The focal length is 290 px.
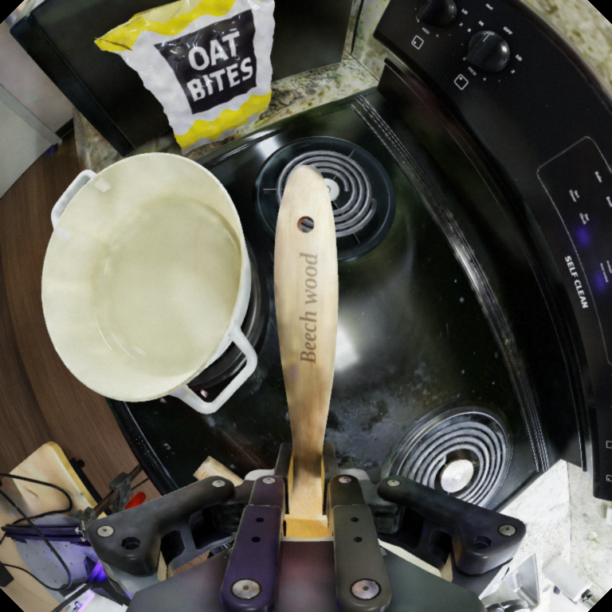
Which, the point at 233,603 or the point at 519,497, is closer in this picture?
the point at 233,603

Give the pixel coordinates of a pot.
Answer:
(160, 300)

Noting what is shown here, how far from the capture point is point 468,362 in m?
0.35

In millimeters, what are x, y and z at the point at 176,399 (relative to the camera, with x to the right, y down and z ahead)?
(-169, 122, 335)

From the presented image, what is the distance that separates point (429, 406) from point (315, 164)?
360mm

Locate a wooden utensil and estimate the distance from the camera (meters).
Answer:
(314, 369), 0.103 meters

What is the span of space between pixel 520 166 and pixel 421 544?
0.31 m

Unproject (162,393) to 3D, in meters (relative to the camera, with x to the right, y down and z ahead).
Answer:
(-0.125, 0.076, 0.220)

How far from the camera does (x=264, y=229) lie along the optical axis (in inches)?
13.95

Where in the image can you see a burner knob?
[482,49]

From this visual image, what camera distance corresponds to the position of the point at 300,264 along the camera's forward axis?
93 millimetres

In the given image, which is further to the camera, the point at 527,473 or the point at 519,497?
the point at 519,497

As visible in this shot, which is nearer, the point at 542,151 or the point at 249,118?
the point at 542,151

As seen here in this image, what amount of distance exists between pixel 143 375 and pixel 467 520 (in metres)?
0.34

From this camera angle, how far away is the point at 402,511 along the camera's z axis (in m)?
0.09

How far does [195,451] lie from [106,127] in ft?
1.65

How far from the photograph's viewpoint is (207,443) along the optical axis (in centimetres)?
33.2

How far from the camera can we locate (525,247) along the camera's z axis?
28.3 centimetres

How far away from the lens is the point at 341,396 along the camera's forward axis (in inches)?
13.56

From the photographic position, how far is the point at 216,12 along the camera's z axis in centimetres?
19.7
